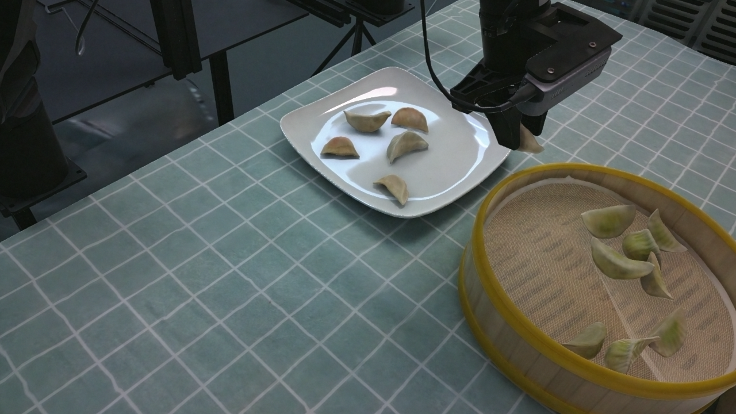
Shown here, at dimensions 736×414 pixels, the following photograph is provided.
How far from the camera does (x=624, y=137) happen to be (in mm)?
719

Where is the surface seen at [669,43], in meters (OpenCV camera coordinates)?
(0.536, -0.291, 0.929)

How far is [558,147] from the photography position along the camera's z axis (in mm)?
693

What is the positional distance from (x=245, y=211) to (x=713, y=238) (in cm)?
47.5

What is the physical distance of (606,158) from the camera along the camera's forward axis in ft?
2.24

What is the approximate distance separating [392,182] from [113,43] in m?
0.52

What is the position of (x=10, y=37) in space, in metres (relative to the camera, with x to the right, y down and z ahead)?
(-0.286, -0.136, 0.419)

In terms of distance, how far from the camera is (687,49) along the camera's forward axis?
919 mm

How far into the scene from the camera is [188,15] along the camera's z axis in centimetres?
72.8

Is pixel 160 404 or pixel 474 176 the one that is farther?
pixel 474 176

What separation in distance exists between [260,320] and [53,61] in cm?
55.4

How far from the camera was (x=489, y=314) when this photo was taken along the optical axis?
0.45m

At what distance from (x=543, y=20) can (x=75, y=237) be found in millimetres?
479

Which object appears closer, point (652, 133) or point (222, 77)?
point (652, 133)

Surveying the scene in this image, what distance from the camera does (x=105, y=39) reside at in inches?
31.90

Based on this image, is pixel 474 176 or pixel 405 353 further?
pixel 474 176

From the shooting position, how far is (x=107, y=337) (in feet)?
1.48
